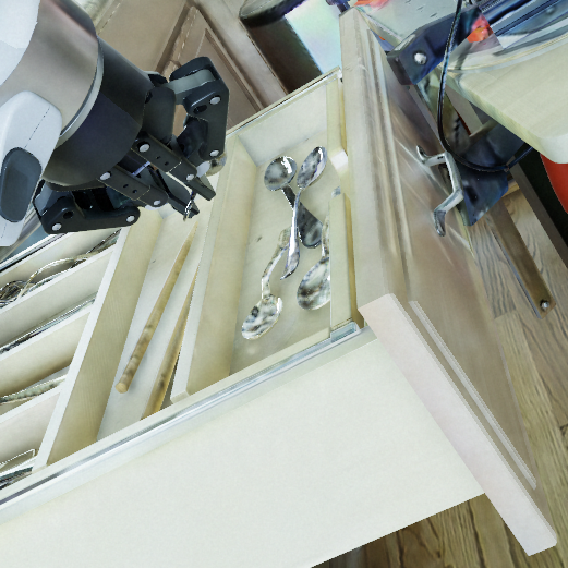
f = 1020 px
From the camera's point of view, which is nearer: point 496,466 or the brown chopstick @ 157,314?
point 496,466
Determine whether point 333,517 or the fork @ 4,475 is closer to the camera.
point 333,517
How far do you reckon the fork @ 4,475 is from the brown chopstick @ 157,314? Give it in inches. Just the number.
5.9
From this vantage point, how far off is point 157,390? Give it in inches. Just the number.
24.2
Please tell me the depth of point 109,120 as seen from the camera. Give it in inches. Just the number.
18.9
Which is further into the scene, point 556,338 or point 178,447?
point 556,338
quick q: point 499,290 under 40 in from the cam?
no
